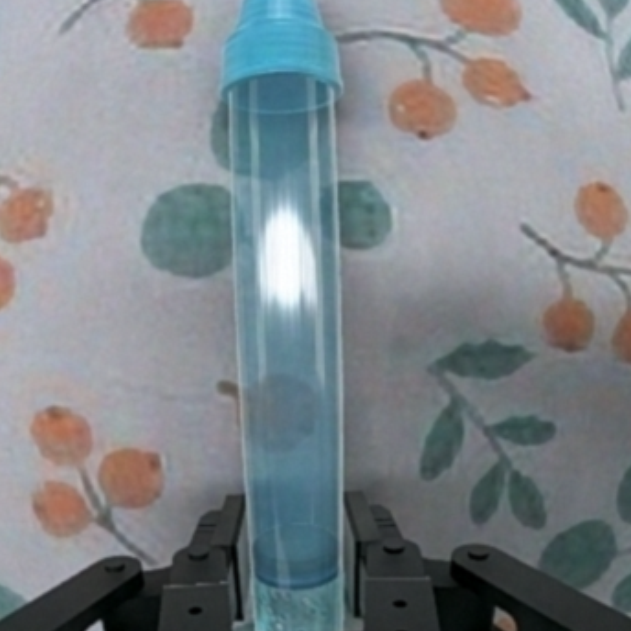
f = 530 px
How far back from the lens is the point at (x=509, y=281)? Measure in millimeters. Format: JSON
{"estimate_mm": 164}
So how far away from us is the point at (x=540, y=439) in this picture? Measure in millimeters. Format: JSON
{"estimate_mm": 167}
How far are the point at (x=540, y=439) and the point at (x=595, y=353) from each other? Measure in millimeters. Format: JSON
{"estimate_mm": 36}
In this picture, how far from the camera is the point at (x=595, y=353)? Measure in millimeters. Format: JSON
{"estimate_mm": 166}
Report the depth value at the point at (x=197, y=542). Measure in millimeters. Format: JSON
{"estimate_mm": 123}
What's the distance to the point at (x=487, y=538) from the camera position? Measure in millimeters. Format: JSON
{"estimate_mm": 167}
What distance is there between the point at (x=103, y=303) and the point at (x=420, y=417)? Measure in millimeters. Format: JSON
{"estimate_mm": 107}
